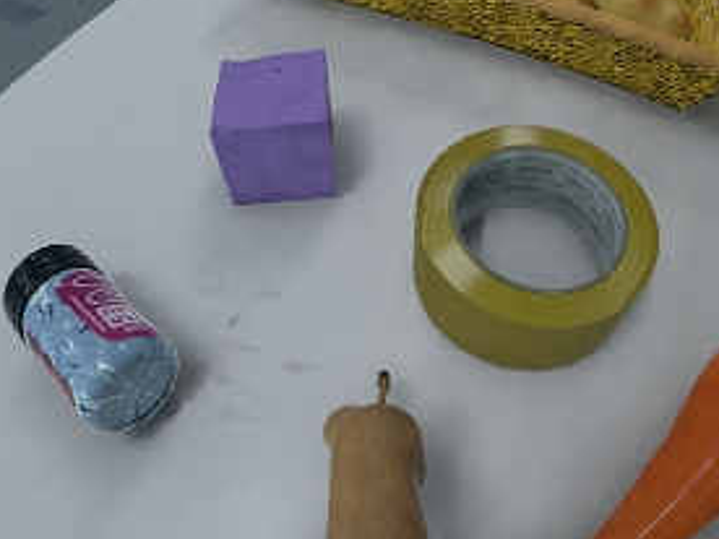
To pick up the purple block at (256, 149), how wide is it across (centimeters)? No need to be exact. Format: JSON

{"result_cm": 6}

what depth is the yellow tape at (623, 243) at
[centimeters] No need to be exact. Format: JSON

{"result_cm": 23}

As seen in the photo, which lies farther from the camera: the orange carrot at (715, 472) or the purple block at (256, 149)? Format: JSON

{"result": "purple block"}

